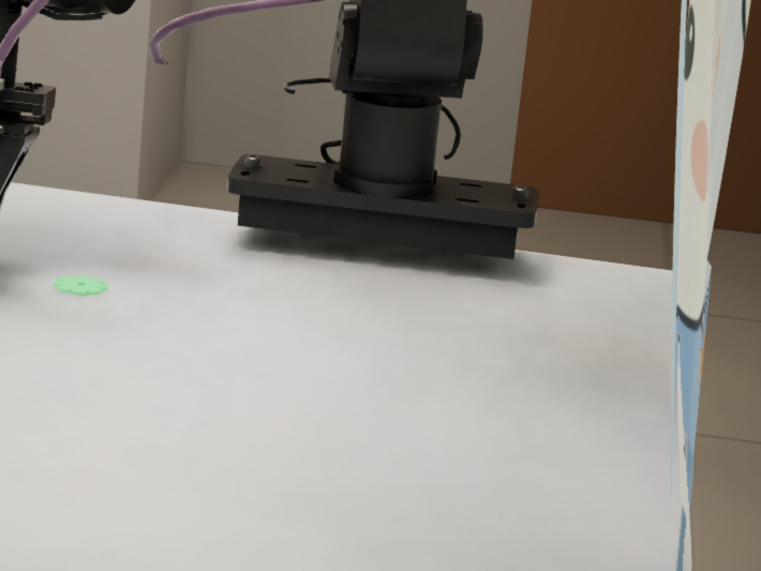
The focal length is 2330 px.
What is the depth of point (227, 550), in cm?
106.5
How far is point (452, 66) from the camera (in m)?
1.452
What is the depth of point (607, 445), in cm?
123.1
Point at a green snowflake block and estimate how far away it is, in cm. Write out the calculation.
Pixel: (94, 284)
Opposite edges: (53, 284), (108, 284)
Apparent size = 108 − 53 = 55 px
Real size ≈ 3.3 cm
Depth = focal length × real size ÷ apparent size = 2330 × 3.3 ÷ 55 = 139.8 cm
